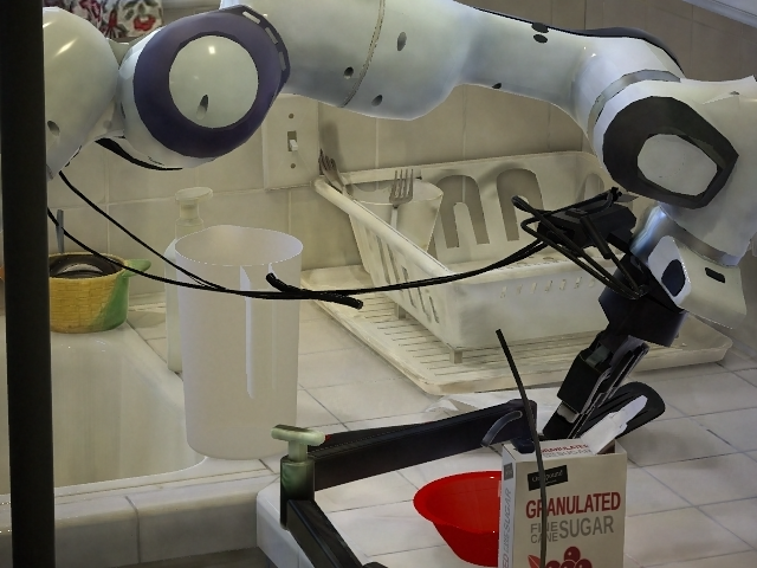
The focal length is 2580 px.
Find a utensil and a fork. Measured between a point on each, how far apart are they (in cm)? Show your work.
Utensil: at (331, 176), depth ≈ 303.5 cm
Fork: at (398, 200), depth ≈ 293.1 cm
Difference across the image ≈ 8.3 cm
Depth difference = 303.5 - 293.1 = 10.4 cm
Straight-line distance = sqrt(difference across the image^2 + depth difference^2) = sqrt(8.3^2 + 10.4^2) = 13.3 cm
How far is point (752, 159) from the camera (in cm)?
210.0
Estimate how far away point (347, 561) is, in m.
1.740
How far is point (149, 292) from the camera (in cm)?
301.2
